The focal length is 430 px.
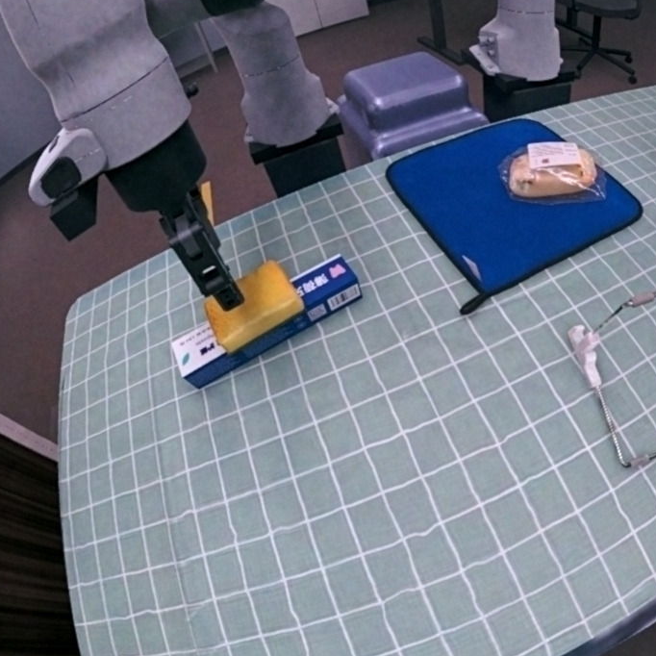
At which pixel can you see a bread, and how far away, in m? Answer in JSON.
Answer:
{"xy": [566, 176], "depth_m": 0.460}

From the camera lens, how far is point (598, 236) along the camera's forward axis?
452 millimetres

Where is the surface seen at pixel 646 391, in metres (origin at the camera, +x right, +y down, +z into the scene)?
(0.320, 0.066, 0.343)

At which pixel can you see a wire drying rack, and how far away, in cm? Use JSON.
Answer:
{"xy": [592, 377], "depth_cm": 36.0}

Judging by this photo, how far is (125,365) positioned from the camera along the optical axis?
1.786ft

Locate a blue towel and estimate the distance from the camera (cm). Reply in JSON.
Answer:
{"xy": [470, 219], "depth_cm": 51.6}

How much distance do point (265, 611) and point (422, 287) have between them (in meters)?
0.39

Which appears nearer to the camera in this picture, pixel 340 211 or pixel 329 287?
pixel 329 287

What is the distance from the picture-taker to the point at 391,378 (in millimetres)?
434

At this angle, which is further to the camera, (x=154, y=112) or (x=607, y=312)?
(x=607, y=312)

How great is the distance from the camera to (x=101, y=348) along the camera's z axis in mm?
577

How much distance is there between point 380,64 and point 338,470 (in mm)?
812

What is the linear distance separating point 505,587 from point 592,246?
40.2cm

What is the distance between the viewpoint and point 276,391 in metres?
0.46

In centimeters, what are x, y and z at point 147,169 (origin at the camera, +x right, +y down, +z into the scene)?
(-12.5, -10.7, 26.2)

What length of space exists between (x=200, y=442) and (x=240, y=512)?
95mm

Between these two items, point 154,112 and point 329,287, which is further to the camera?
point 329,287

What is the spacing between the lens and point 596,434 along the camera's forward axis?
1.114 feet

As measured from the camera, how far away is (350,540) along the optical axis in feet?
1.17

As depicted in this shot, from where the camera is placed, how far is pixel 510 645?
0.26m

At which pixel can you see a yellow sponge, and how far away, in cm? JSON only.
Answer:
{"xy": [254, 322], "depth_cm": 42.9}
